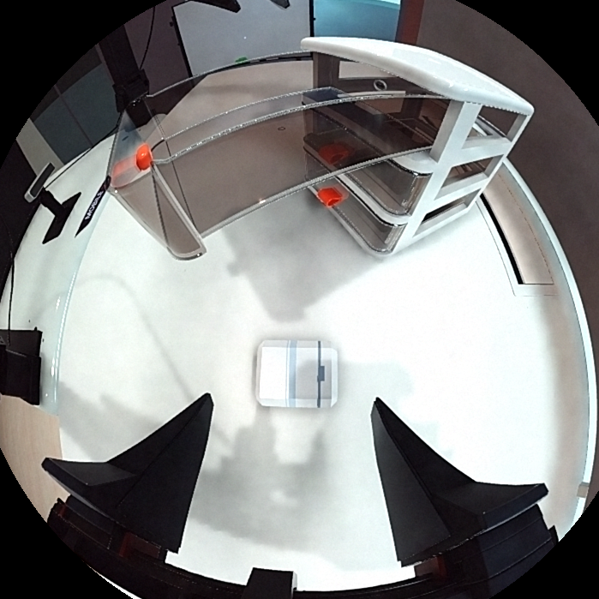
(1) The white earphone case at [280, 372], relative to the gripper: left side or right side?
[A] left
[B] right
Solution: A
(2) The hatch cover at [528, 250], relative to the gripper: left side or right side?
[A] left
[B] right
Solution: B
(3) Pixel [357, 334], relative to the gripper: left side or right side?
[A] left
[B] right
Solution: B
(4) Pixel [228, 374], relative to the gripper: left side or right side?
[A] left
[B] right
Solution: A
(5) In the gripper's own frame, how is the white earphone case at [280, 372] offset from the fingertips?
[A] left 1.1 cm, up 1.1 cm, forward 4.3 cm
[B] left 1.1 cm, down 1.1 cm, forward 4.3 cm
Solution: B
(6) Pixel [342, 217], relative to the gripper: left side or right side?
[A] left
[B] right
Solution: B
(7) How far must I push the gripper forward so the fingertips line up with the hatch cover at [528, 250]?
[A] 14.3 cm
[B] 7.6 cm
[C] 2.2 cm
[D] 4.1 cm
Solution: A
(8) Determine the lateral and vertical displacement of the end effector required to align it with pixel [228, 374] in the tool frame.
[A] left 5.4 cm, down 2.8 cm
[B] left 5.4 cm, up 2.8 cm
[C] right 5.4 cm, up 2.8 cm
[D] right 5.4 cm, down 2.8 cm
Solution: A
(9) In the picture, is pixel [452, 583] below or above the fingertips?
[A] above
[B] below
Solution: B
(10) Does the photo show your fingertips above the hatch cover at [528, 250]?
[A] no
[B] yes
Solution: A
